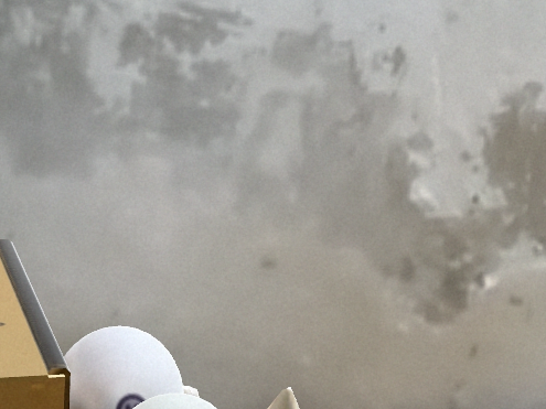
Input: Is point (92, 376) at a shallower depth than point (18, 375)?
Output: nope
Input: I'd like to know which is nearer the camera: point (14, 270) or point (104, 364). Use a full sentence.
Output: Measured from the camera, the closer of point (14, 270) and point (104, 364) is point (14, 270).
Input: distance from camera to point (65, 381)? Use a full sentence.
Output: From where the picture was taken, point (65, 381) is about 508 mm away.
